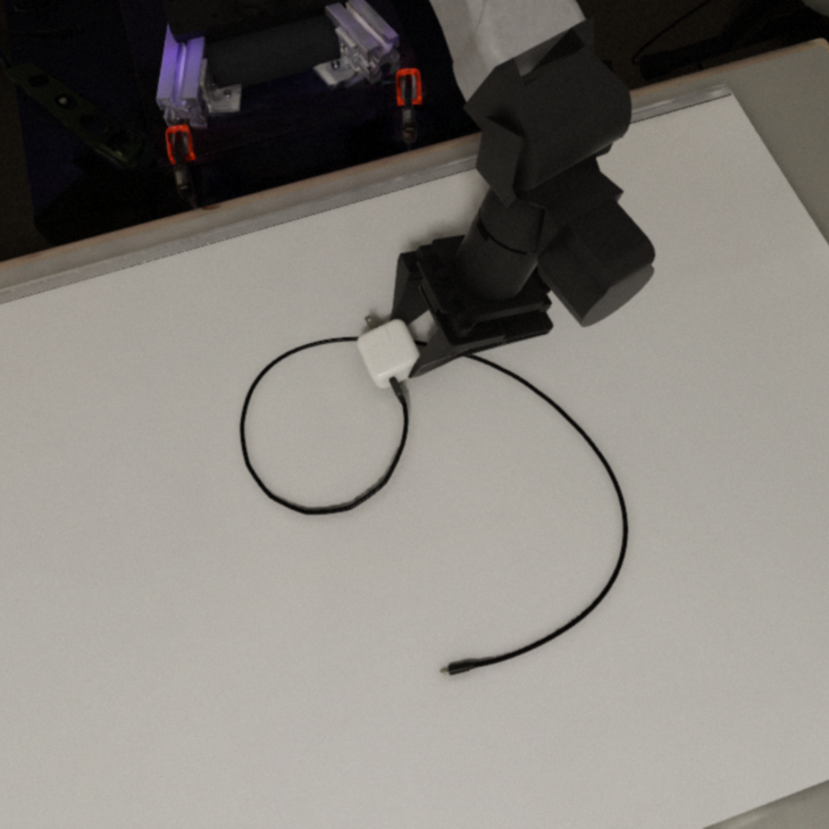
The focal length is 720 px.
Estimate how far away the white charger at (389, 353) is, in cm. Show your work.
Physical size: about 4.9 cm
Opposite edges: (377, 327), (402, 380)
Size in pixels = sqrt((402 - 377)^2 + (380 - 327)^2) = 59 px
Depth = focal length * physical size / size in pixels = 720 * 4.9 / 59 = 59.8 cm
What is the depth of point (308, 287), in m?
0.67
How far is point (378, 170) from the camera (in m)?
0.73
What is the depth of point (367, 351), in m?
0.60
